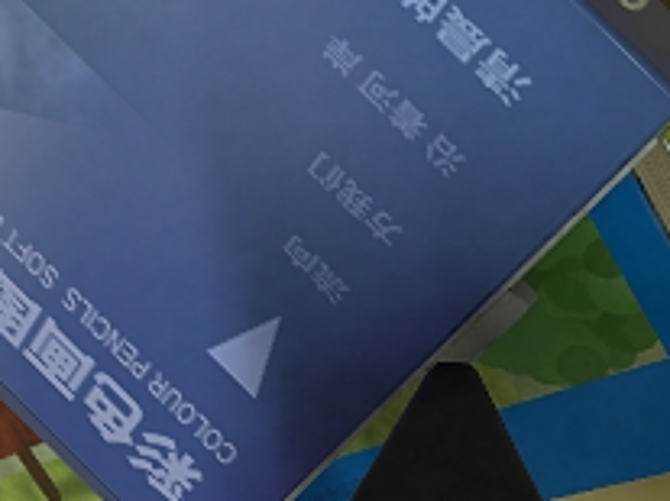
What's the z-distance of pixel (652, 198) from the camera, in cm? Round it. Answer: The camera is separated from pixel (652, 198) by 11 cm.
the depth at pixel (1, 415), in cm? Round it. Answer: The range from the camera to pixel (1, 415) is 19 cm.
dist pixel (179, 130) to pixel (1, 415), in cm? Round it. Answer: In the real scene, pixel (179, 130) and pixel (1, 415) are separated by 9 cm, point to point.
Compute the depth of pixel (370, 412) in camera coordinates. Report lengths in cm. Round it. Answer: The camera sees pixel (370, 412) at a depth of 12 cm.
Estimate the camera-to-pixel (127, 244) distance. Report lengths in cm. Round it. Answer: The z-distance from the camera to pixel (127, 244) is 13 cm.
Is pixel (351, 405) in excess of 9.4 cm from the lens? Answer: Yep
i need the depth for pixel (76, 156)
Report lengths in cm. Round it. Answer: From the viewpoint of this photo, pixel (76, 156) is 13 cm away.
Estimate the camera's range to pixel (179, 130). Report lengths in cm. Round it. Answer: From the viewpoint of this photo, pixel (179, 130) is 12 cm away.
